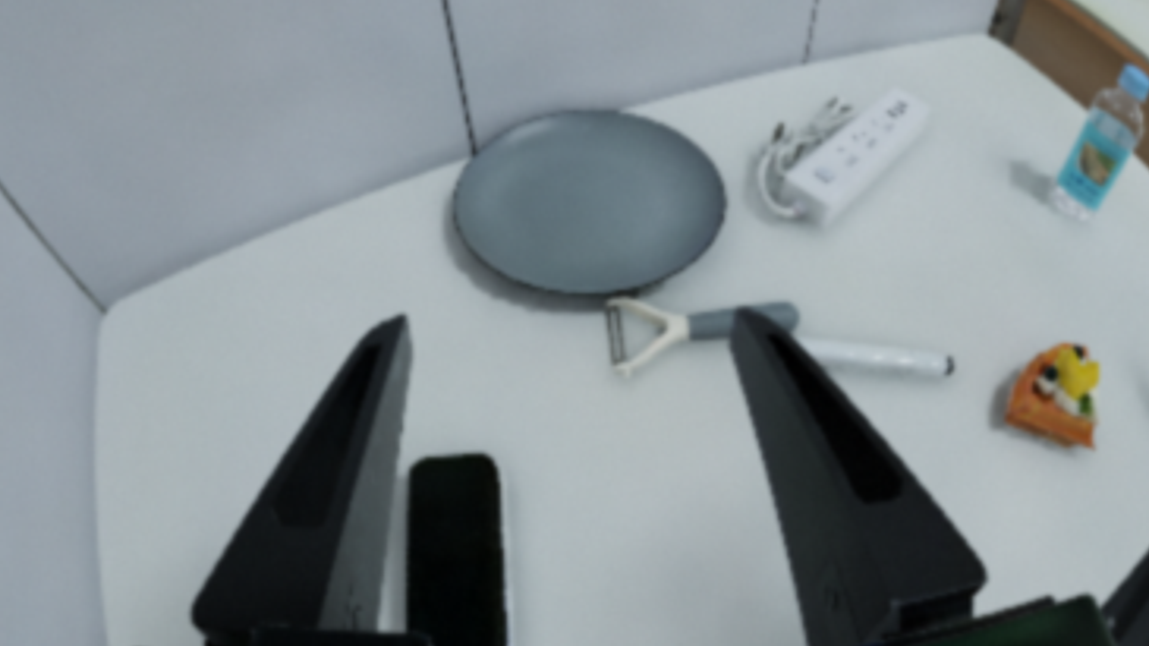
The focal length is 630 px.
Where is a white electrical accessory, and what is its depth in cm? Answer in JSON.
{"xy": [769, 152], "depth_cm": 51.1}
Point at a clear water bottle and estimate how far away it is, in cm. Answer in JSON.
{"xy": [1100, 159], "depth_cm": 40.2}
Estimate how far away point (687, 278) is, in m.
0.472
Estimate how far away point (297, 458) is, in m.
0.087
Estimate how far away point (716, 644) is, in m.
0.322
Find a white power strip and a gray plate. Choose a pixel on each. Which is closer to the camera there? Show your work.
White power strip: at (813, 181), depth ~ 47.5 cm
Gray plate: at (536, 174), depth ~ 54.7 cm
Depths: 47.5 < 54.7
Answer: white power strip
